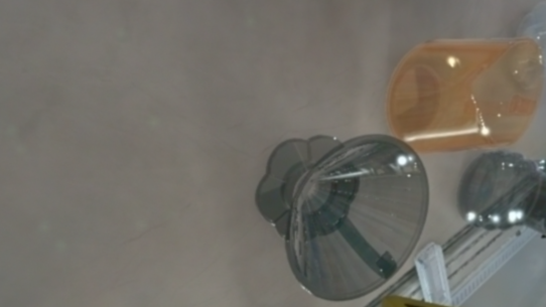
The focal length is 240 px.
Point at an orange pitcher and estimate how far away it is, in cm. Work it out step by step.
Location: (424, 103)
Edges: (463, 39), (465, 149)
Size in pixels = √((465 − 463)² + (149 − 39)²) = 110 px
Actual size ≈ 8.3 cm
Depth = focal length × actual size / size in pixels = 240 × 8.3 / 110 = 18.1 cm
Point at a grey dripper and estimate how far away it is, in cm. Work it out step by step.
Location: (379, 188)
Edges: (265, 219), (426, 216)
Size in pixels = √((426 − 265)² + (219 − 216)²) = 161 px
Actual size ≈ 12.0 cm
Depth = focal length × actual size / size in pixels = 240 × 12.0 / 161 = 17.9 cm
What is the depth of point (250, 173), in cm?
18.8
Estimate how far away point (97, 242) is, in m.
0.15
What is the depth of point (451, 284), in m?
0.38
